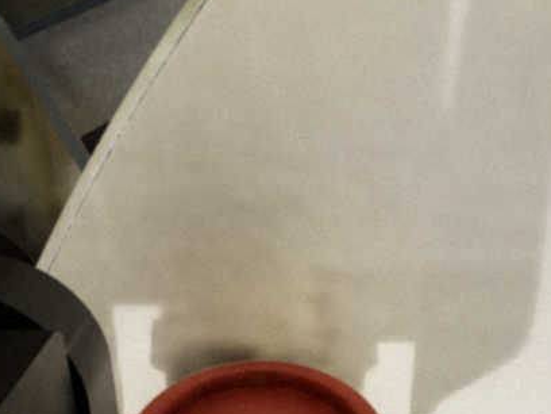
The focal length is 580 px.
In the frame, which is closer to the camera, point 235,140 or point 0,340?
point 0,340

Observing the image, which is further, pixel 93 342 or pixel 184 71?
pixel 184 71

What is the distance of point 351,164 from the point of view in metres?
0.136

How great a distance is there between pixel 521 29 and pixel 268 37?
56mm

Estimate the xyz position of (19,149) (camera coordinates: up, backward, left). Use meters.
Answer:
(0.033, -0.342, 0.149)

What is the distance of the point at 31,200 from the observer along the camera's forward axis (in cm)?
34.8

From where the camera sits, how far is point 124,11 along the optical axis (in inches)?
46.53

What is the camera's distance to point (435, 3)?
12.9 cm

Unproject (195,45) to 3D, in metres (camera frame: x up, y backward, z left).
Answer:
(0.036, -0.132, 0.018)

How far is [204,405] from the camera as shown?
0.134 meters

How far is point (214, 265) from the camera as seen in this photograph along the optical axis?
0.142 meters

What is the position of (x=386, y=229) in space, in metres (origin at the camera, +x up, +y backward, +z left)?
(-0.006, -0.139, -0.027)

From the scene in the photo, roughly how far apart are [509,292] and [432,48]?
0.205 ft

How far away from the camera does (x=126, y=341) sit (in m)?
0.146

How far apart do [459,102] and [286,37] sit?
0.138 feet

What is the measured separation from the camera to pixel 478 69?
0.132 metres

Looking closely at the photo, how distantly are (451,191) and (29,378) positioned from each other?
5.10 inches

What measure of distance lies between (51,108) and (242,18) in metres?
0.252

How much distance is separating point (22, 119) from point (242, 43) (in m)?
0.249

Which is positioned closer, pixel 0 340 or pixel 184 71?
pixel 0 340

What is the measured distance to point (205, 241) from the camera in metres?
0.141
